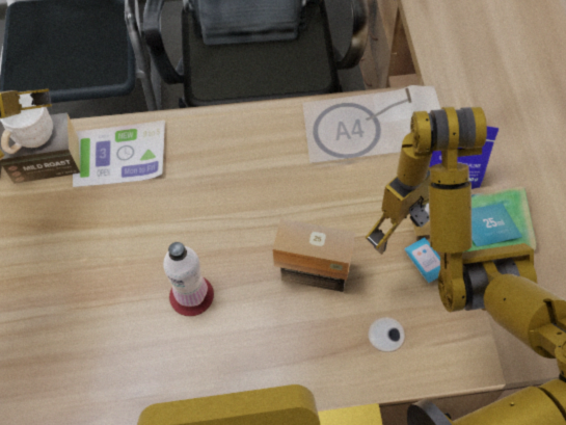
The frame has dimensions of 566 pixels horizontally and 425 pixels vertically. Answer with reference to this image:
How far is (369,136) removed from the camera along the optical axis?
1.738 meters

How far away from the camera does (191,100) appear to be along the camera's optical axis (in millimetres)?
2233

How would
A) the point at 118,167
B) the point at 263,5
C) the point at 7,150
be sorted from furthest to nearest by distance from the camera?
1. the point at 263,5
2. the point at 118,167
3. the point at 7,150

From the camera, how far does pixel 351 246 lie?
143.3 cm

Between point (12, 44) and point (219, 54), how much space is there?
0.692 metres

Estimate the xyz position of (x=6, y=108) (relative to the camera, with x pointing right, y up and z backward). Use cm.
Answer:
(-45.0, 16.9, -123.0)

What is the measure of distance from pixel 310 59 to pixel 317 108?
0.559 m

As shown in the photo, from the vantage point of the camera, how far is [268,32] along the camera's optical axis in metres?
2.300

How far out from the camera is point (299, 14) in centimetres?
229.5

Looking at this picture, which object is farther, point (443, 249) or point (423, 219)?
point (423, 219)

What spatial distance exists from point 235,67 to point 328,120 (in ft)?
2.045

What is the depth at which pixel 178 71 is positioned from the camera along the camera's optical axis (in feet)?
7.583

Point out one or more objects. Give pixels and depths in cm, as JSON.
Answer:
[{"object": "visitor chair", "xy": [43, 44], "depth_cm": 243.9}, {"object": "flat rectangular sheet", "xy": [354, 115], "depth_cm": 176.9}, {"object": "white printed sheet", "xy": [134, 157], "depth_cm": 172.5}, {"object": "long orange box", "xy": [292, 239], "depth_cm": 144.4}, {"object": "drink bottle", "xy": [193, 282], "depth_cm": 143.6}]

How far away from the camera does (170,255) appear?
1363 mm

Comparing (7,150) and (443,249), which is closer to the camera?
(443,249)

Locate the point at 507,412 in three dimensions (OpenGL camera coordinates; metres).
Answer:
(0.260, -0.231, -0.849)

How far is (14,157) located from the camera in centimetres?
161.6

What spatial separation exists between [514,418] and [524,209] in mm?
843
